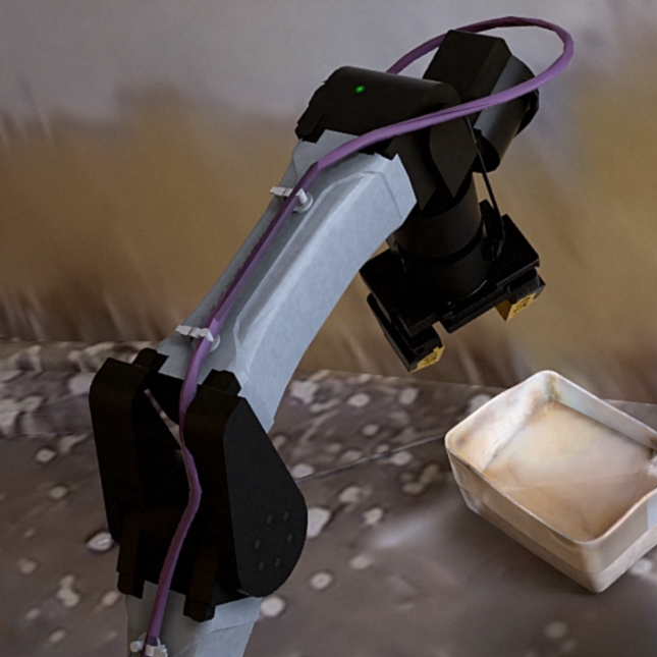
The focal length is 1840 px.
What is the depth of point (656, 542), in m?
1.379
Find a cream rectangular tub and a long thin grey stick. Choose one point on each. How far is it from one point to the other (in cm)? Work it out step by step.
Cream rectangular tub: pixel (617, 501), depth ≈ 137.4 cm
Long thin grey stick: pixel (382, 453), depth ≈ 151.9 cm
Difference across the image ≈ 17.9 cm
Depth difference = 151.9 - 137.4 = 14.5 cm
Distance = √(difference across the image² + depth difference²) = √(17.9² + 14.5²) = 23.0 cm
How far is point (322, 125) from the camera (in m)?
1.039
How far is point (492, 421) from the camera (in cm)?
144.4
